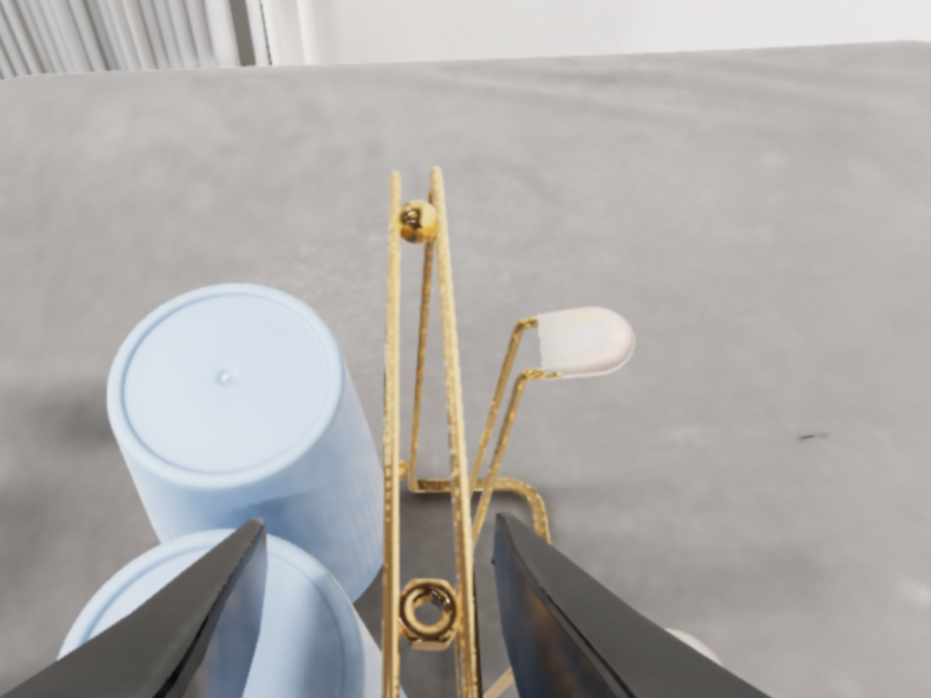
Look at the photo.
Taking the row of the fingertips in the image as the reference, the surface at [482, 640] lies below it.
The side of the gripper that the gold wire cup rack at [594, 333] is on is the right.
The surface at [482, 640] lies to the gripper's right.
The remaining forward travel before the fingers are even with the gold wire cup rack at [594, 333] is 0.062 m.
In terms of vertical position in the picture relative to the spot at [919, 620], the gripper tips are further up.
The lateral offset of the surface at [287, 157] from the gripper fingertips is 0.059 m to the left.
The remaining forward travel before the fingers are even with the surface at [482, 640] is 0.110 m.
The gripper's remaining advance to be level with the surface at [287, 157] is 0.385 m.
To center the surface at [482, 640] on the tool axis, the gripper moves 0.039 m to the right and 0.122 m down.
